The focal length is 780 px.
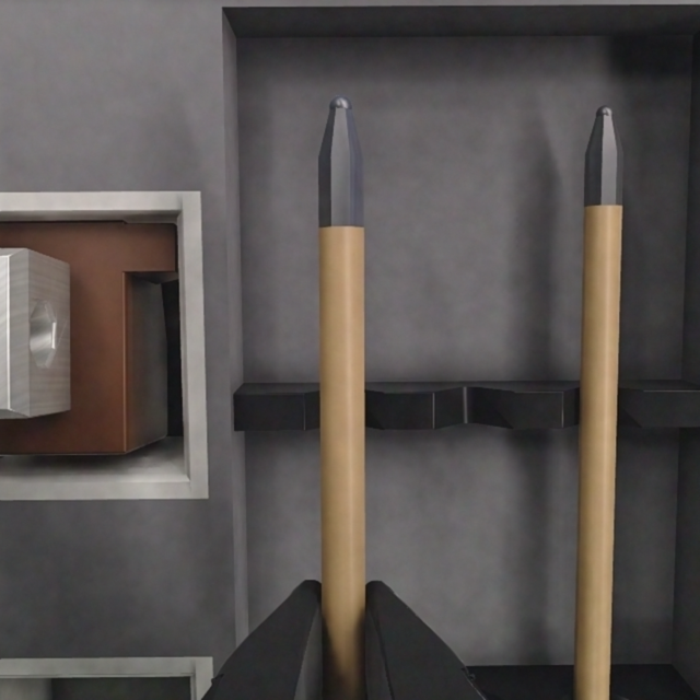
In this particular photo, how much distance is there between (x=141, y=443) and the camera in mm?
169

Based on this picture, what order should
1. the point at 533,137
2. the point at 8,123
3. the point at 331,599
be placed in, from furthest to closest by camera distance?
the point at 533,137 → the point at 8,123 → the point at 331,599

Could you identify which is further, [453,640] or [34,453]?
[453,640]

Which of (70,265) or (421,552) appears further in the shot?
(421,552)

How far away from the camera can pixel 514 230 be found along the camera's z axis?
17.5 centimetres

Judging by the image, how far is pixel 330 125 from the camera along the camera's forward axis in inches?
4.71

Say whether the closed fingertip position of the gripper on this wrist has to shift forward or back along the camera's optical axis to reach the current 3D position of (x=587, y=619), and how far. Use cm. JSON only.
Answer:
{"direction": "forward", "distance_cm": 3.2}

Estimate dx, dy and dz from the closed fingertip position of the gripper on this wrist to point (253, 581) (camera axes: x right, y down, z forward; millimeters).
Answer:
(-22, 7, 46)

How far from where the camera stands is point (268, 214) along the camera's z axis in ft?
0.57

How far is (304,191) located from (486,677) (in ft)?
0.39

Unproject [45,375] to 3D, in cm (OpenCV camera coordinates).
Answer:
(-5.7, 0.5, 14.5)

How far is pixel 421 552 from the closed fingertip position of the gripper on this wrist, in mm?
49

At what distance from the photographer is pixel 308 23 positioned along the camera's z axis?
0.16 meters

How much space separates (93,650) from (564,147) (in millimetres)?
148

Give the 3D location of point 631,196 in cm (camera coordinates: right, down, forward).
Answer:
(6.3, -3.4, 17.4)

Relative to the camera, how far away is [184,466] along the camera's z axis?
0.545 ft

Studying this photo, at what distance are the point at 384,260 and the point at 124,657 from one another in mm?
101

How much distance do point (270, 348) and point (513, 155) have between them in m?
0.07

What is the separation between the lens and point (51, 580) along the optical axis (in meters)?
0.16

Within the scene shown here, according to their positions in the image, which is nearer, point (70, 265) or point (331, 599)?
point (331, 599)

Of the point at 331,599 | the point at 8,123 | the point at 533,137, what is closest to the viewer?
the point at 331,599

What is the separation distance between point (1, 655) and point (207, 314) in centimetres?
8.4

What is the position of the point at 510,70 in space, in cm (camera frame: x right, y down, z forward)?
(3.5, -6.1, 17.1)

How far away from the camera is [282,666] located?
10.7cm

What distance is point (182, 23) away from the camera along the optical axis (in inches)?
5.93

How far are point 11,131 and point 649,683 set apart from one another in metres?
0.18

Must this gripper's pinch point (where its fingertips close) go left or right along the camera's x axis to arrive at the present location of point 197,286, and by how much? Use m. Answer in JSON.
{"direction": "left", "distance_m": 0.029}
